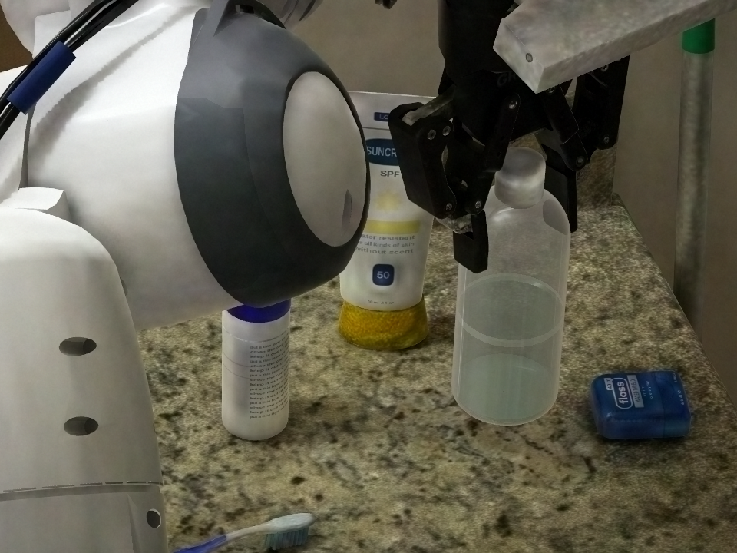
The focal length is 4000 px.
How far does the camera sit from the white bottle @ <252, 355>?
[a] 1.52 m
[b] 2.13 m
[b]
Find out if point <500, 166> is farther than 4 m from the camera
[a] No
[b] Yes
[a]
Need depth of the clear plastic bottle @ <516, 378> from the camera.
[a] 1.00 m
[b] 0.47 m
[c] 4.59 m
[d] 2.14 m
[d]
